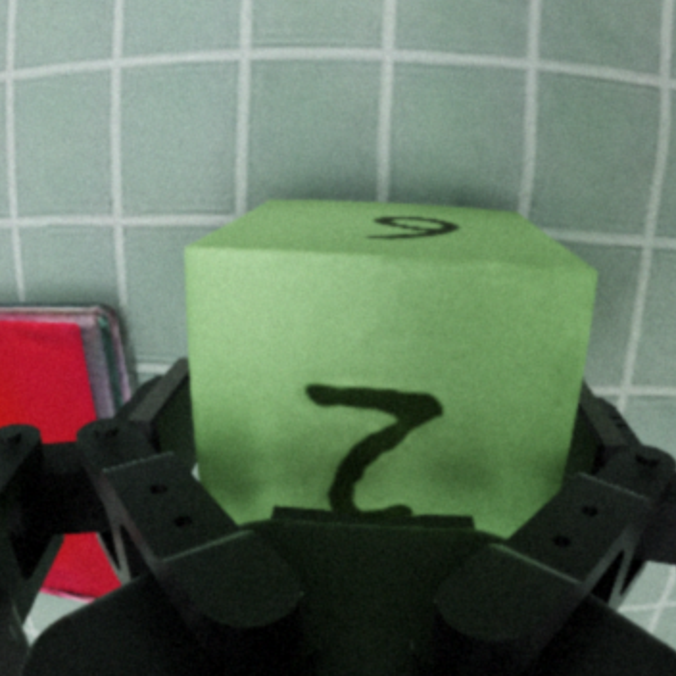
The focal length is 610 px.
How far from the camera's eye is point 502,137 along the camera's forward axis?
0.156m

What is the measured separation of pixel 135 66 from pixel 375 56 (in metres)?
0.069

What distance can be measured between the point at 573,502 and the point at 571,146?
0.111 m

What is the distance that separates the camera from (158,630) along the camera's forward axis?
2.57 inches

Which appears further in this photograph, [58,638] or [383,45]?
[383,45]

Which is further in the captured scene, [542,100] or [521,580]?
[542,100]

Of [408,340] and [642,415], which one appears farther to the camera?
[642,415]

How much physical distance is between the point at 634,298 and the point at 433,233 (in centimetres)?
8.4

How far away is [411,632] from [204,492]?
0.035 m

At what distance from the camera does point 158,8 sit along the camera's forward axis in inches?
6.00

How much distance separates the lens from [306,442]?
0.112 metres

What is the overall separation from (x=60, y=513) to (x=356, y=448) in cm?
5.8

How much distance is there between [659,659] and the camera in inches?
2.31

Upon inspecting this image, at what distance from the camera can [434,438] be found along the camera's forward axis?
10.9 centimetres

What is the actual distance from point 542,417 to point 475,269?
0.100 feet

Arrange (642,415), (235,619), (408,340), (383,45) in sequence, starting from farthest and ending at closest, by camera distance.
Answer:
(642,415), (383,45), (408,340), (235,619)

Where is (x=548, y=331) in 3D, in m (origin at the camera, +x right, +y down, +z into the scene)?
(0.036, -0.001, 0.100)

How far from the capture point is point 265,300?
0.340ft

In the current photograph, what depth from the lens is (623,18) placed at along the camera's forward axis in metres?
0.141

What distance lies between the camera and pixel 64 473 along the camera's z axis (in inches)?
4.06

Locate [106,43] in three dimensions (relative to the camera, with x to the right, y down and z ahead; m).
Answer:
(-0.069, -0.086, 0.157)

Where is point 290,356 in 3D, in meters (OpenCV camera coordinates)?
(-0.008, 0.003, 0.107)

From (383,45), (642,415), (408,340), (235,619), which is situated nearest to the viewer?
(235,619)
